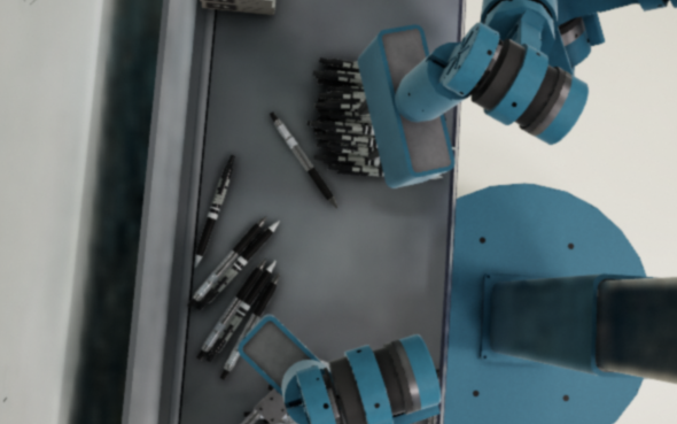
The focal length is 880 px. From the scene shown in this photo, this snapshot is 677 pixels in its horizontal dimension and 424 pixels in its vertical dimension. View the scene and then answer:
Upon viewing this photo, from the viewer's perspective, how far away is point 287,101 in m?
1.085

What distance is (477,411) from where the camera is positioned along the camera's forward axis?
176.2cm

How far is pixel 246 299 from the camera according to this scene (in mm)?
1047

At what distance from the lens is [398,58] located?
2.707 ft

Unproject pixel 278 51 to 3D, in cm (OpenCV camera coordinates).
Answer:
(-7.5, -19.9, 109.0)

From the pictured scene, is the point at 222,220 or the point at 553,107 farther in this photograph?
the point at 222,220

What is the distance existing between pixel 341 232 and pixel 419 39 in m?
0.316

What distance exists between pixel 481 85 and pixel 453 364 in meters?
1.174

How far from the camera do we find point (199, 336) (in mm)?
1047

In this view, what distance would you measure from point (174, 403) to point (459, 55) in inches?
22.45

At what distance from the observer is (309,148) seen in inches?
42.57

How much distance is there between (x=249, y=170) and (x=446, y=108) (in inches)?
14.93

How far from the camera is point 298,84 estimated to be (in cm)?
108.8

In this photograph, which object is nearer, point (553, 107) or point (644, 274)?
point (553, 107)

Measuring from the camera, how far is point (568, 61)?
3.050ft

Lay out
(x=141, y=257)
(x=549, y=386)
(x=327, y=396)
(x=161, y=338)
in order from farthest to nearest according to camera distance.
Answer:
(x=549, y=386)
(x=161, y=338)
(x=141, y=257)
(x=327, y=396)

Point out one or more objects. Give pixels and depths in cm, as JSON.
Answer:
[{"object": "black pen", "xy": [262, 280], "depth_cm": 105.0}]

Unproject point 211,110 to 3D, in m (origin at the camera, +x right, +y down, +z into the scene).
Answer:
(-0.155, -0.123, 1.075)
